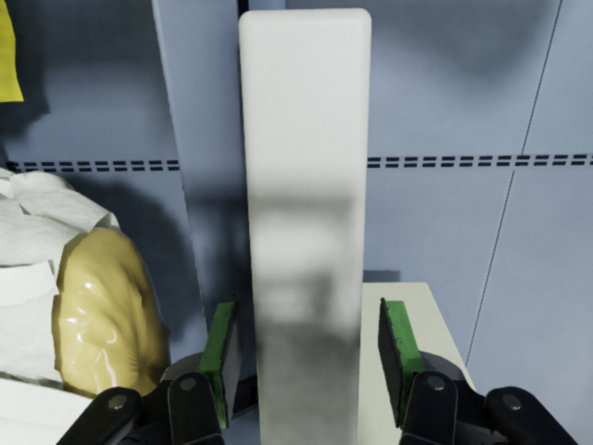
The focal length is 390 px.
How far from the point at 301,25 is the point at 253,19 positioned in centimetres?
1.4

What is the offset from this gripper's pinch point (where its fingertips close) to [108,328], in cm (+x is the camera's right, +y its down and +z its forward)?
(-12.8, 3.1, 9.2)

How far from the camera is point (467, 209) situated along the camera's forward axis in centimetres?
55.7

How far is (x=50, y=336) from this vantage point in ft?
0.75

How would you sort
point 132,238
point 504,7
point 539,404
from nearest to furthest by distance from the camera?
point 539,404 → point 504,7 → point 132,238

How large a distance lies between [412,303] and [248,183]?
0.41 m

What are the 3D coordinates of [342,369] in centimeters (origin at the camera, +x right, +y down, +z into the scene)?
(1.7, 5.5, 14.6)

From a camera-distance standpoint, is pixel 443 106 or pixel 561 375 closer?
pixel 443 106

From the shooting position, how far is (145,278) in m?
0.30

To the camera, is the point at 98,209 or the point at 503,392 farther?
the point at 98,209

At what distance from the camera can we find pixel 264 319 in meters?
0.14

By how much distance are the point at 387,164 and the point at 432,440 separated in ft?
1.52

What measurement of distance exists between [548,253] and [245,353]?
56.5 cm

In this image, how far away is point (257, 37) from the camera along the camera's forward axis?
0.373ft

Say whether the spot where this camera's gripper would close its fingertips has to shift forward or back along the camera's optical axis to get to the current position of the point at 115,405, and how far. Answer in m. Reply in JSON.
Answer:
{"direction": "back", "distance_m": 0.055}

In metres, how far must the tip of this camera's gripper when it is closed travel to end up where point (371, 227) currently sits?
0.43

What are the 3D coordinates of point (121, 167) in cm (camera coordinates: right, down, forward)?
(-24.2, -7.6, 53.5)

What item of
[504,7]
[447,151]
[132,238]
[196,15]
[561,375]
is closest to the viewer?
[196,15]

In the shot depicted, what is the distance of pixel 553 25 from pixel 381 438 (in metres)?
0.48

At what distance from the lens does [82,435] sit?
96 mm

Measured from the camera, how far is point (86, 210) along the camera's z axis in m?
0.29

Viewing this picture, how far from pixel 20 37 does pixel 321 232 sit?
0.51 m

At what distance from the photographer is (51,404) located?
23.3 cm

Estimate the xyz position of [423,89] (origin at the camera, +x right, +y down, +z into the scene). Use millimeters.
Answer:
(156, -163, 473)

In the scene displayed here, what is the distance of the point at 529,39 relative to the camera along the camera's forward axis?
446mm

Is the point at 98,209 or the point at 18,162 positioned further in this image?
the point at 18,162

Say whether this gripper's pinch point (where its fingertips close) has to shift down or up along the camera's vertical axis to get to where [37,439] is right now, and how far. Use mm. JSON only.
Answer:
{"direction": "down", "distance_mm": 97}
